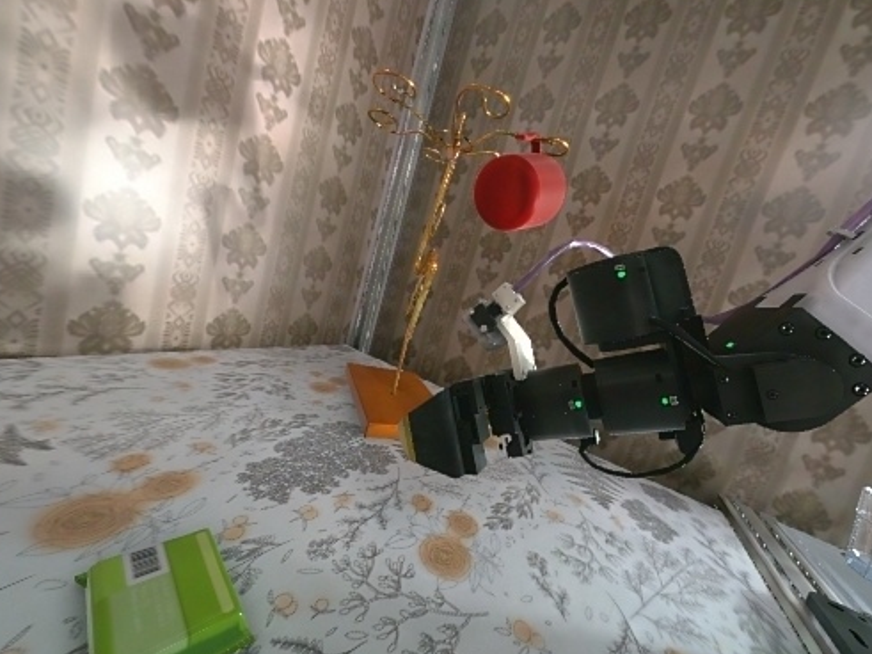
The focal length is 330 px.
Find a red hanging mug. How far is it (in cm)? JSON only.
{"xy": [512, 187], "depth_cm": 32.5}
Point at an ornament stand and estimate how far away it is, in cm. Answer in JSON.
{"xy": [373, 404], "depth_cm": 42.6}
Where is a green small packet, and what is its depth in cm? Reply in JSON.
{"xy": [142, 596], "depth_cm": 15.1}
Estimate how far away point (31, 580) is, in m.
0.160
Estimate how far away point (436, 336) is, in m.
0.723
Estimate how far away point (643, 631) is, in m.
0.231
